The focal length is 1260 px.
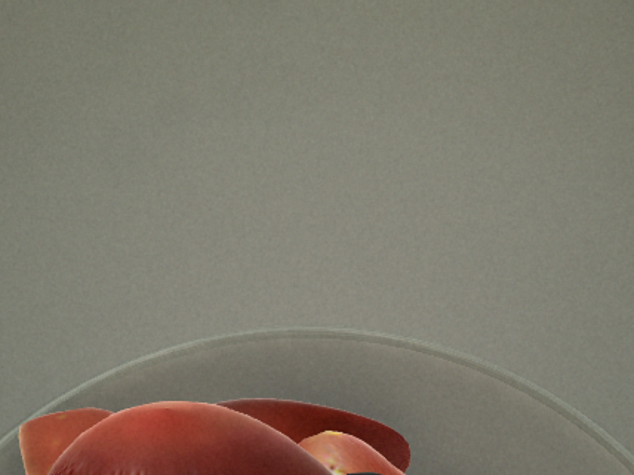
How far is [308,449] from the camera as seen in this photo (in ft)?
0.546

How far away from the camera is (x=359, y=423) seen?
17.7 cm

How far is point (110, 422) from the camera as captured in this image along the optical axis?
0.270 ft

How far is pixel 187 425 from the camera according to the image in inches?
3.18

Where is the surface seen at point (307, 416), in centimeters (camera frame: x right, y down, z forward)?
(-0.1, 2.5, 17.5)

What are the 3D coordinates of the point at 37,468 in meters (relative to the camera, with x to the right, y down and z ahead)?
(-0.039, 0.032, 0.176)

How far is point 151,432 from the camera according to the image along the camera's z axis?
8.0 cm

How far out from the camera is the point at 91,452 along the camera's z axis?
8.1 cm

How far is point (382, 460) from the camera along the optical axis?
0.167 meters

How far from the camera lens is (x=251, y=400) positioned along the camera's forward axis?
178 mm

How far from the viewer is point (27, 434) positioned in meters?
0.179

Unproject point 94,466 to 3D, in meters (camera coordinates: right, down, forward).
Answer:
(-0.014, 0.015, 0.080)
